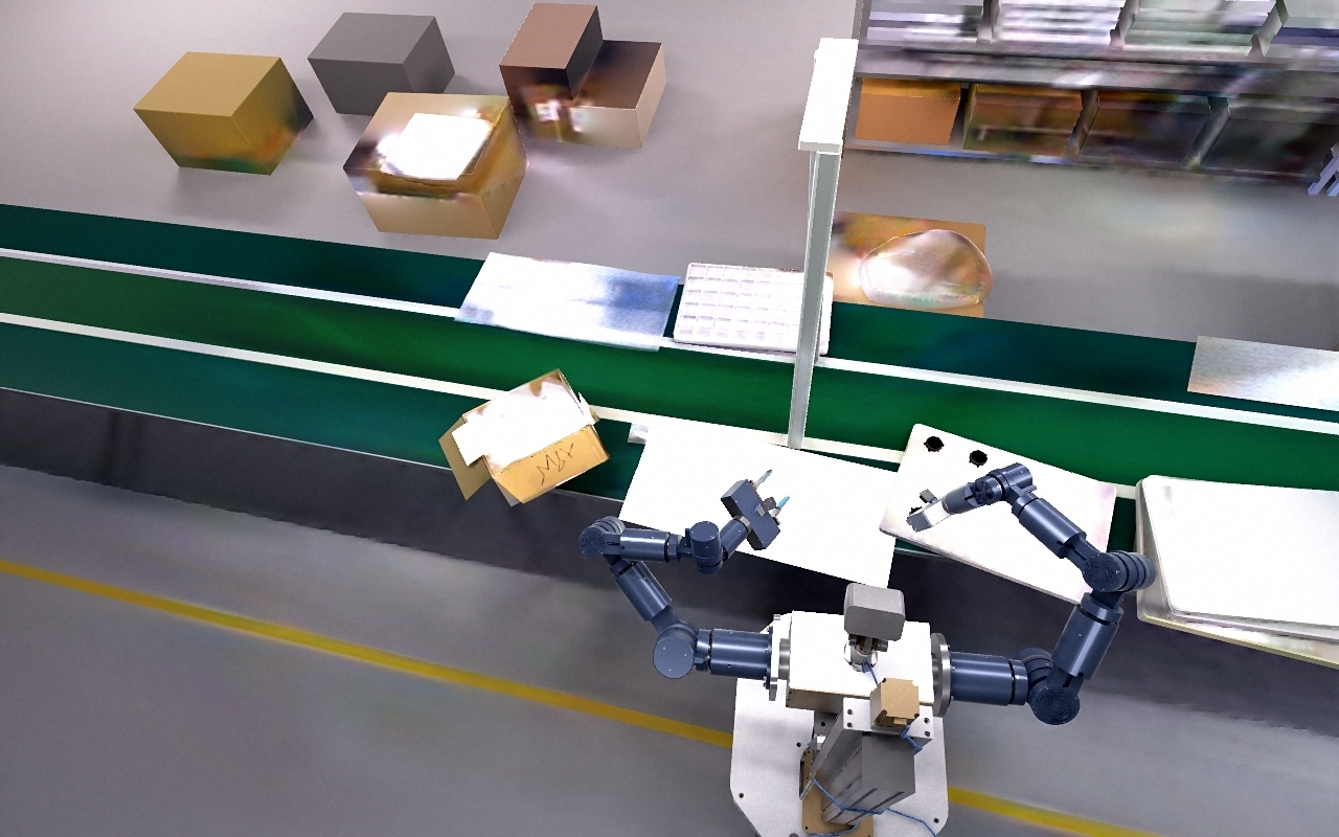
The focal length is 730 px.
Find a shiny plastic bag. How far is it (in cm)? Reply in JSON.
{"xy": [942, 253], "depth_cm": 252.5}
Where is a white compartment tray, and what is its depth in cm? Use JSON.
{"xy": [767, 306], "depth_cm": 235.4}
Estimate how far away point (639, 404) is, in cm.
222.8
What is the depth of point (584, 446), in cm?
195.4
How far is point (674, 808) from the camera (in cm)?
220.8
